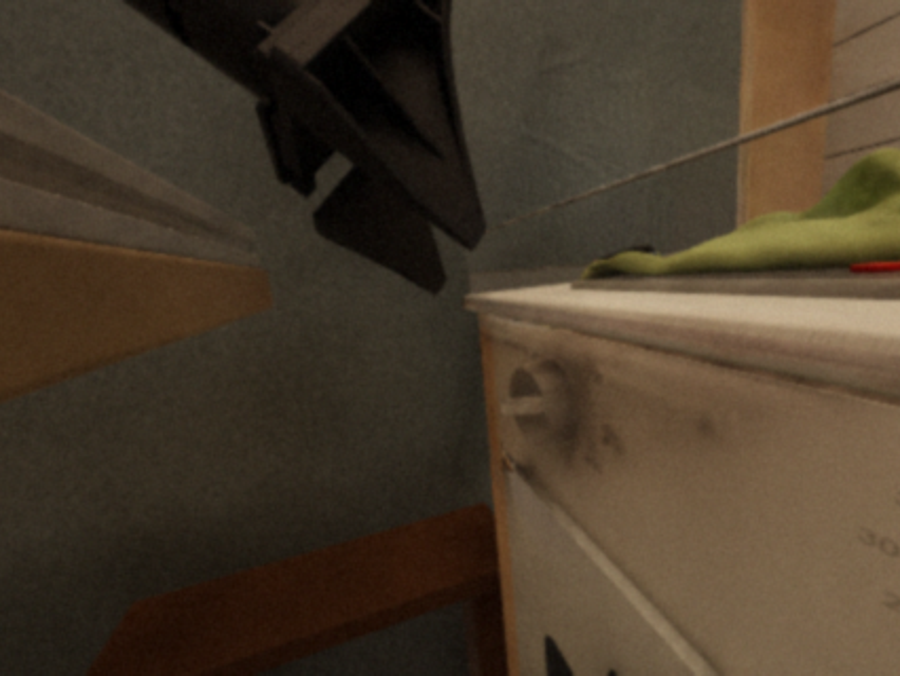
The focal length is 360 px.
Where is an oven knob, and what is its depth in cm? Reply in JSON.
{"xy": [554, 415], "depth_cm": 13.6}
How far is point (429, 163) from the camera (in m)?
0.138
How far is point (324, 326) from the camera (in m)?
0.309
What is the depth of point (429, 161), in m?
0.139
